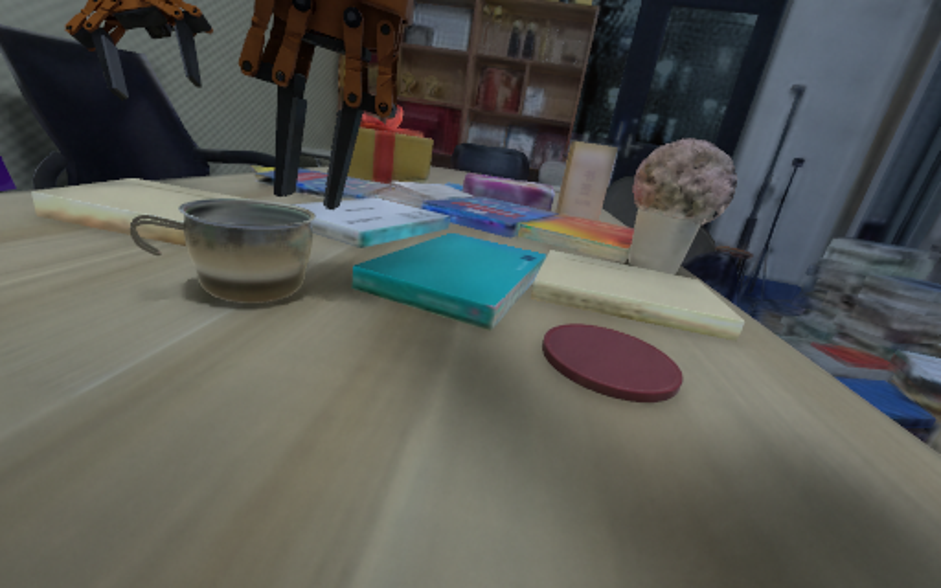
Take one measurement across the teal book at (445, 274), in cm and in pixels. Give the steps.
Real span ≈ 13.4 cm
Opposite edges: (376, 257), (522, 293)
Apparent span = √((522 − 376)² + (293 − 257)²) = 150 px
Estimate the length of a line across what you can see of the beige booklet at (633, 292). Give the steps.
Real span ≈ 18.3 cm
Opposite edges: (537, 273), (738, 314)
Apparent span = √((738 − 537)² + (314 − 273)²) = 205 px
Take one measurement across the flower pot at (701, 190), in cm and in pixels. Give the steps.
Real span ≈ 10.3 cm
Opposite edges: (635, 175), (700, 225)
Apparent span = √((700 − 635)² + (225 − 175)²) = 82 px
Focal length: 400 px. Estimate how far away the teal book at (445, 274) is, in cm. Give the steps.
Depth = focal length × real span / apparent span = 400 × 13.4 / 150 = 35.7 cm
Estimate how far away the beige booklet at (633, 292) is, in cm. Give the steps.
Depth = focal length × real span / apparent span = 400 × 18.3 / 205 = 35.7 cm
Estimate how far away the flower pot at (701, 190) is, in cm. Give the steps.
Depth = focal length × real span / apparent span = 400 × 10.3 / 82 = 50.2 cm
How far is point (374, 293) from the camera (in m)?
0.33
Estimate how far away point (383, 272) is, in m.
0.32
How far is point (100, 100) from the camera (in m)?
1.30
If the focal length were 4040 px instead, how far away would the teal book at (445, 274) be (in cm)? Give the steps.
Depth = focal length × real span / apparent span = 4040 × 13.4 / 150 = 360.9 cm
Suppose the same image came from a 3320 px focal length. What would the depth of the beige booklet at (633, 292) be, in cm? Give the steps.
Depth = focal length × real span / apparent span = 3320 × 18.3 / 205 = 296.4 cm
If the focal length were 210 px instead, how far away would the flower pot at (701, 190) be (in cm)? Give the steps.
Depth = focal length × real span / apparent span = 210 × 10.3 / 82 = 26.4 cm
